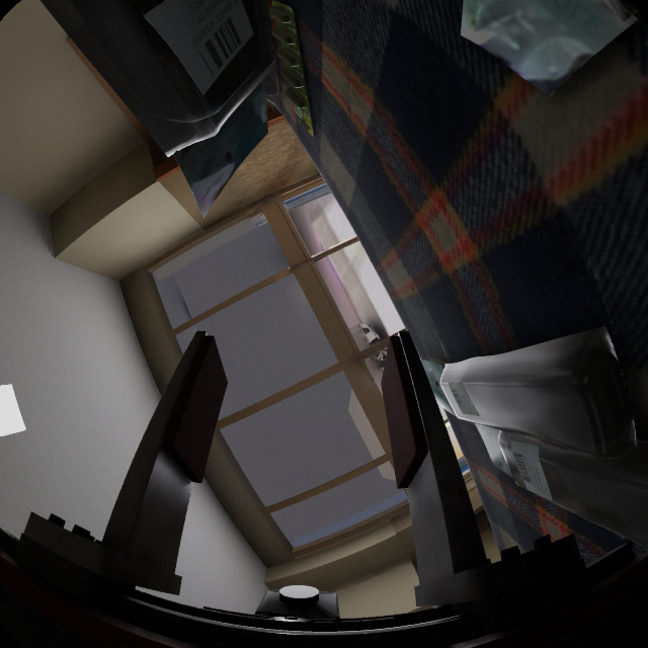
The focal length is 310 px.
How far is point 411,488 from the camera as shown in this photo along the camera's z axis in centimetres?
7.2

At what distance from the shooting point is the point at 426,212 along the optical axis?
174mm

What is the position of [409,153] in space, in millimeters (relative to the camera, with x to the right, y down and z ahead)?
(50, -99, 154)

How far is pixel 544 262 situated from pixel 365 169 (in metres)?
0.168

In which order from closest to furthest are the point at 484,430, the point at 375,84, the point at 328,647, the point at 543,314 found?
the point at 328,647, the point at 543,314, the point at 375,84, the point at 484,430

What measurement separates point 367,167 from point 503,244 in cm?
13.9

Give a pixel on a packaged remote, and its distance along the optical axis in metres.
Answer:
[585, 400], 0.077 metres

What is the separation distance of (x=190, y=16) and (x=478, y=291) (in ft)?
0.583

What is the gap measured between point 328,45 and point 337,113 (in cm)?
6.4

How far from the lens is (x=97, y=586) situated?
29mm

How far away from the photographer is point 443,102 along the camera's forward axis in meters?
0.104

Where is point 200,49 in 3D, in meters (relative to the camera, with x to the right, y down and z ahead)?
(-0.028, -0.062, 0.045)

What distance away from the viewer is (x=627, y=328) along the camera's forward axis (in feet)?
0.226

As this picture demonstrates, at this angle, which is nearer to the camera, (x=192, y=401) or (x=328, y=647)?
(x=328, y=647)

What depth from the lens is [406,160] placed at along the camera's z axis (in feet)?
0.531

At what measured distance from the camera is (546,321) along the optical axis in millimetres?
114

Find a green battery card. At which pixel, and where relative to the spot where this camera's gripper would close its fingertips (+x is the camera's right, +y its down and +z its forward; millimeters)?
(288,53), offset (-25, -255, 95)

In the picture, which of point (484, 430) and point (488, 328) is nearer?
point (488, 328)

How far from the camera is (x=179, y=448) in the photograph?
6.6 centimetres
